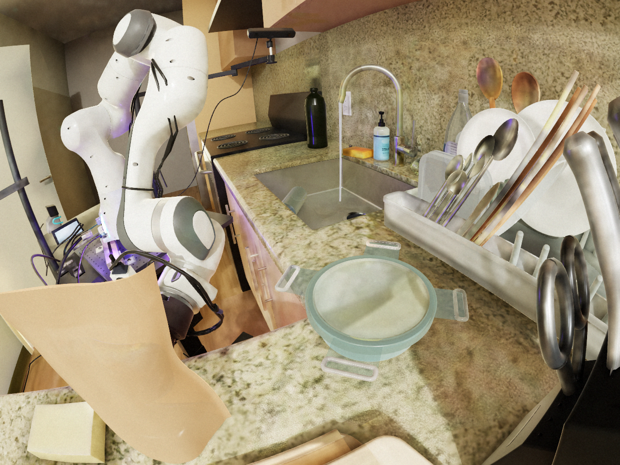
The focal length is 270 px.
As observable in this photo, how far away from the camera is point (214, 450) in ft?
0.609

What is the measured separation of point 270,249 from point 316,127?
81.4 centimetres

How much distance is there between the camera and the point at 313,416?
0.221 metres

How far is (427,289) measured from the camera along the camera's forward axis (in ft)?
0.946

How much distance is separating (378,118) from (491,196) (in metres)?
0.836

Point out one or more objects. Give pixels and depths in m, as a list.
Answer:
- thin curved orange sheet (112, 371): 0.122 m
- dark bottle (316, 116): 1.114 m
- yellow sponge (84, 425): 0.161 m
- spoon (479, 167): 0.263 m
- kitchen scissors (571, 331): 0.102 m

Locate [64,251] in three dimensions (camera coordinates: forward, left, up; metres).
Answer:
(0.628, 0.801, -0.062)

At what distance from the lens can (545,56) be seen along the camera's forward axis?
0.355 metres

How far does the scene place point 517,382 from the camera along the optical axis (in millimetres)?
207

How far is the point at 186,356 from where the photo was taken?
2.961 ft

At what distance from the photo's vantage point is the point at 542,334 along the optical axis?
0.097m

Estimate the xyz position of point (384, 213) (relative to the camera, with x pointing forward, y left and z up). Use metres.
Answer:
(0.445, -0.126, 0.032)

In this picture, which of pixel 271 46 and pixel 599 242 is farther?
pixel 271 46

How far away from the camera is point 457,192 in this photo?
0.320m

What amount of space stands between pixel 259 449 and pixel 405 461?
0.128 m

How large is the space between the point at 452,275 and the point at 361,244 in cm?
17.2

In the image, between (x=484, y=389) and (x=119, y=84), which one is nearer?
(x=484, y=389)

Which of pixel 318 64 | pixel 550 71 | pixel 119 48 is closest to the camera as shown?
pixel 119 48
